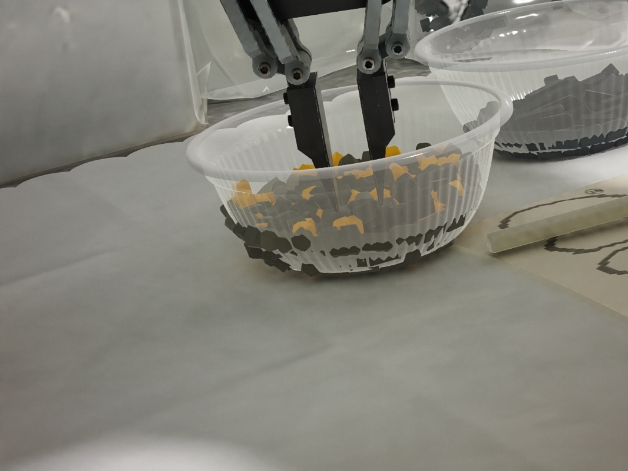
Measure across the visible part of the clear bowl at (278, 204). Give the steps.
Physical span ≈ 11.8 cm
Edge pixels: (222, 202), (492, 156)
Span in pixels = √((492 − 222)² + (202 − 156)²) = 274 px
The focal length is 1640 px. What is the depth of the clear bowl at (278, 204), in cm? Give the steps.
Depth = focal length × physical span ÷ span in pixels = 1640 × 11.8 ÷ 274 = 70.6 cm
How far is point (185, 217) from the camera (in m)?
0.834
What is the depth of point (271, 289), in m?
0.710
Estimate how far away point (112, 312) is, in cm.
71.3
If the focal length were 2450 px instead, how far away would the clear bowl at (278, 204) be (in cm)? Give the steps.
Depth = focal length × physical span ÷ span in pixels = 2450 × 11.8 ÷ 274 = 105.5 cm
